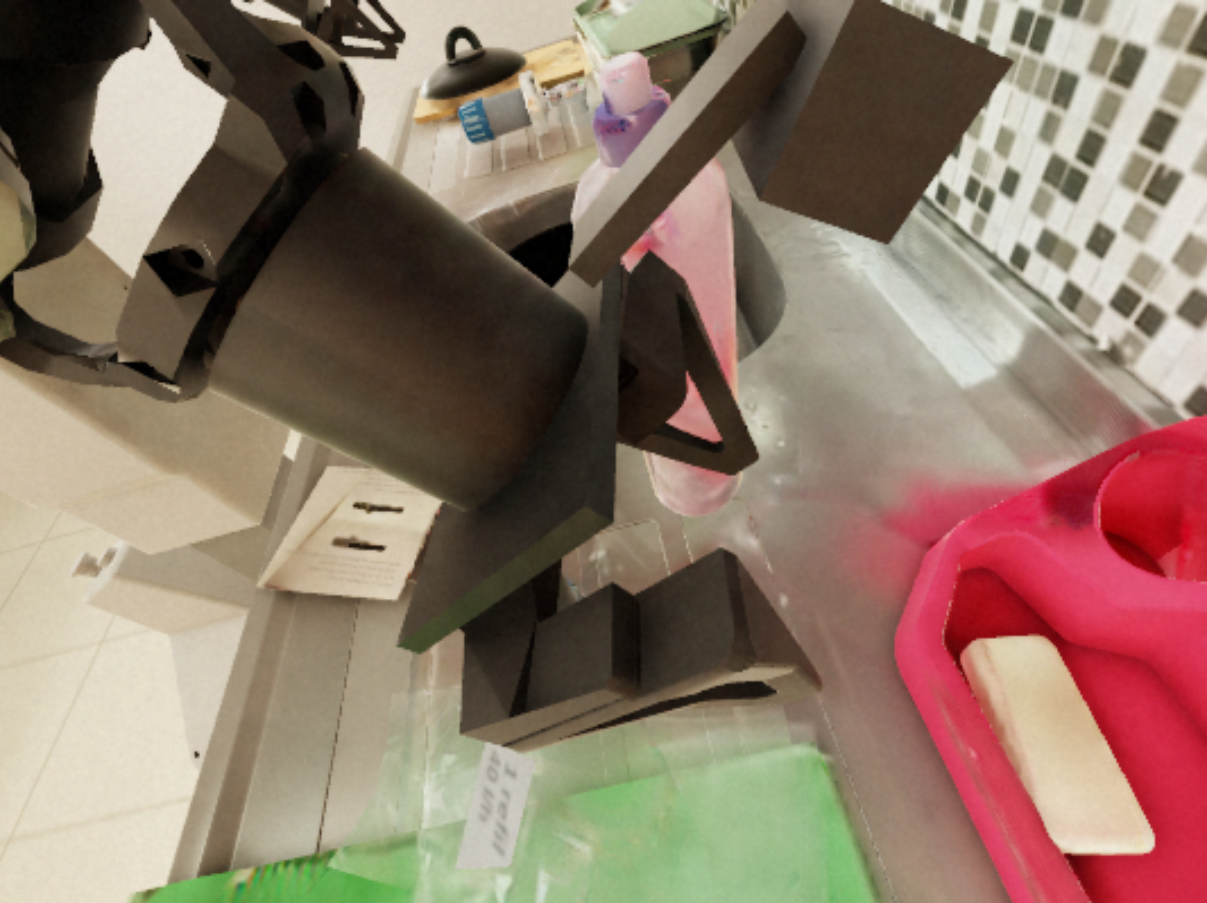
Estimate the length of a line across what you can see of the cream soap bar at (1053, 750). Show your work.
True span ≈ 3.5 cm
Edges: (1017, 770), (1098, 727)
Apparent span = √((1098 − 1017)² + (770 − 727)²) = 92 px
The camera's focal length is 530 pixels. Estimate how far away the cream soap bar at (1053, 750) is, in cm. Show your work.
Depth = focal length × true span / apparent span = 530 × 3.5 / 92 = 20.2 cm
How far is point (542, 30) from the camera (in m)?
1.47
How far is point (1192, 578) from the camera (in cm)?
23.7
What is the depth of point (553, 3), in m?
1.43
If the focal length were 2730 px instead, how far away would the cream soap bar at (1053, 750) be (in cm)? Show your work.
Depth = focal length × true span / apparent span = 2730 × 3.5 / 92 = 103.9 cm
